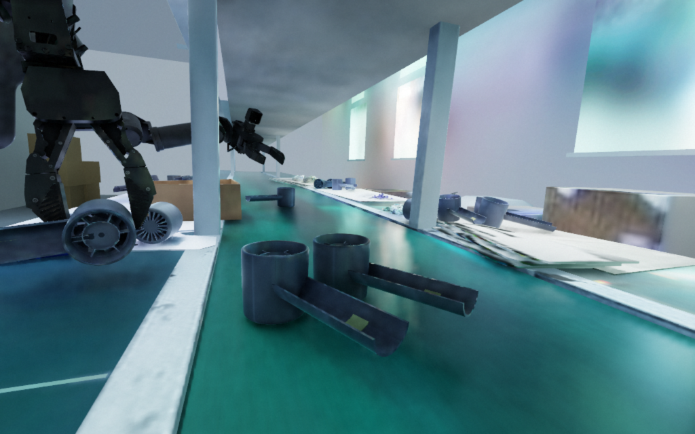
Tell me the distance from the viewpoint to point [671, 258]. Report lengths in cm. Digits only.
=> 54
How far apart are point [671, 258] and point [252, 53] in real space, point to point (cm)? Digits only.
=> 104
If I drew a straight line from point [101, 367] to point [201, 276], how long would it be (cm)? Digits only.
=> 17
Which one is farther, camera-wise: point [201, 276] or point [139, 390]?
=> point [201, 276]
Tell me how far into the scene point [631, 254] sits, measured from the camera. Report lengths in cm. Digits only.
=> 56
Give the depth of point [3, 110] relative to the camera. Report lengths in cm. Digits only.
=> 64
